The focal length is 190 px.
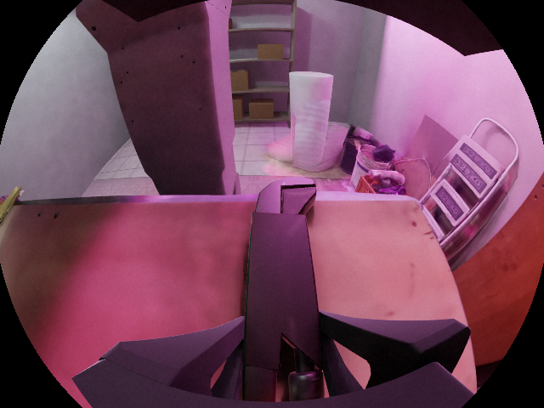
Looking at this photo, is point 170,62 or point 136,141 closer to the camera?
point 170,62

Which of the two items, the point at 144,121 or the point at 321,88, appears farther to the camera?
the point at 321,88

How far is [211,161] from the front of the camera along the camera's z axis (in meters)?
0.332

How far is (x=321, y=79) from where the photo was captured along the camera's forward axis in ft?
4.196

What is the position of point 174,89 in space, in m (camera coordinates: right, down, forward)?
(-0.148, -0.173, 0.229)

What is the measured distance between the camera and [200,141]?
30.0cm

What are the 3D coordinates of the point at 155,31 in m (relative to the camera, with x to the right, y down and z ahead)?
(-0.163, -0.242, 0.155)

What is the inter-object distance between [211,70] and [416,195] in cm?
152.5

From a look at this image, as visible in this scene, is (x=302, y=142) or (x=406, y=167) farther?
(x=302, y=142)

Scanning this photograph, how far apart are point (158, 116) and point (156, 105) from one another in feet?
0.067

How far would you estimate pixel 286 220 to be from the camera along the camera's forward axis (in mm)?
126

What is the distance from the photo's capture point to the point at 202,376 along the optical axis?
0.030m

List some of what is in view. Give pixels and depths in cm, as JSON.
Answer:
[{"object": "standing roll", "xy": [308, 150], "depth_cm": 179.1}, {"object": "pipe wrench", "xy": [291, 314], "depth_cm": 8.3}, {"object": "plastic crate", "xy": [360, 188], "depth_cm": 137.6}, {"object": "stepladder", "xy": [462, 155], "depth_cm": 73.3}]

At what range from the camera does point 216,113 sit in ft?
0.887

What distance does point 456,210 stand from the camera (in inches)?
30.92

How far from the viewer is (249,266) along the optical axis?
0.336 feet

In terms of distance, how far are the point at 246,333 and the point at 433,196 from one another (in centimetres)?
140.3

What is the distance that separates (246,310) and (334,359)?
49 mm
